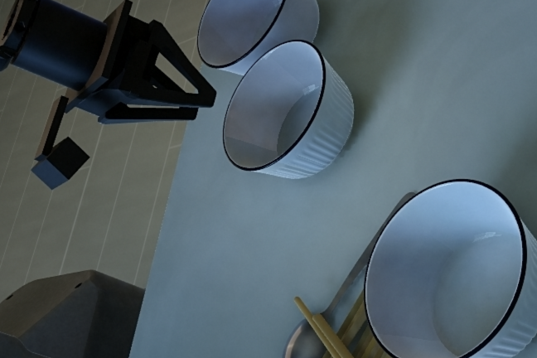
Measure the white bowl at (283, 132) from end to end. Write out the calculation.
Physical size ≈ 10.9 cm
Edge pixels: (279, 176), (303, 39)
Apparent size = √((303 − 279)² + (176 − 39)²) = 139 px
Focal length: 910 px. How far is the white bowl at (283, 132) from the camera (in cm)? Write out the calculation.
Distance from the camera = focal length × physical size ÷ apparent size = 910 × 10.9 ÷ 139 = 71.4 cm
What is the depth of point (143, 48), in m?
0.69
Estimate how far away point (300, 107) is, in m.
0.76
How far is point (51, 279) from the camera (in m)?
1.25
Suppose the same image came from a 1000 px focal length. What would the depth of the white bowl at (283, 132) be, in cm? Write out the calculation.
Distance from the camera = focal length × physical size ÷ apparent size = 1000 × 10.9 ÷ 139 = 78.4 cm
